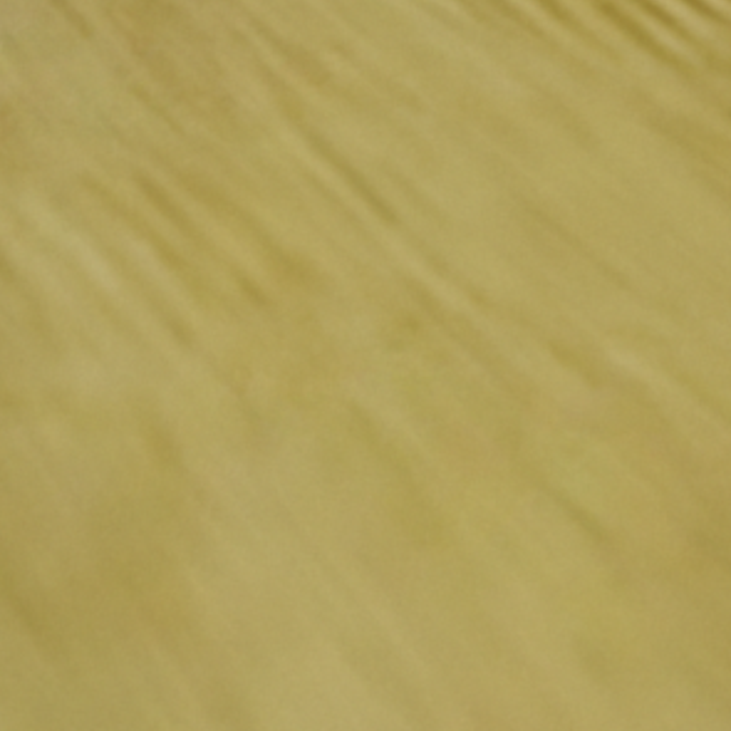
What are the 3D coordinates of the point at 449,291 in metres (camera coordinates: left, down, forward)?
(-0.011, -0.010, 0.182)

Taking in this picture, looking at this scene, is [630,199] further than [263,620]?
Yes

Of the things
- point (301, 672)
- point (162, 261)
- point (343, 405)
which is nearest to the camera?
point (301, 672)

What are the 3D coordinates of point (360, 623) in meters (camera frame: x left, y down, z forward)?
(0.001, 0.029, 0.154)

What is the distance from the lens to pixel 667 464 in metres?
0.156

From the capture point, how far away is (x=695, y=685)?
0.455 ft

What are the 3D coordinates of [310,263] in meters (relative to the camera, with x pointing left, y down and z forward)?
(0.007, -0.014, 0.192)

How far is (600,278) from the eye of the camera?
0.177 metres

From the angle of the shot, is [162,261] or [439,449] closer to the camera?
[439,449]

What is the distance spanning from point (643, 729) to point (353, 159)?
0.099 meters

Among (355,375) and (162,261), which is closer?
(355,375)

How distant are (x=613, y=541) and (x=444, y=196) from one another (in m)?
0.062

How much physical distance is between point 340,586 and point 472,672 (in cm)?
2.0

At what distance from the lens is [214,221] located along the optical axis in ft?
0.667

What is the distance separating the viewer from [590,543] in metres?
0.152

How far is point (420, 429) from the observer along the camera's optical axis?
16.9 centimetres

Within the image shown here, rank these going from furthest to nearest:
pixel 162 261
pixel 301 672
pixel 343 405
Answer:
pixel 162 261 > pixel 343 405 > pixel 301 672

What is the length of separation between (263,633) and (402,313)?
0.048 metres

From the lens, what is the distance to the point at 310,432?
173mm

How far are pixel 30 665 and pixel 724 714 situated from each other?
0.260ft

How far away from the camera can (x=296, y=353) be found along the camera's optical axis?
0.183 meters

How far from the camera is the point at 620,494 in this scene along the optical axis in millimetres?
155
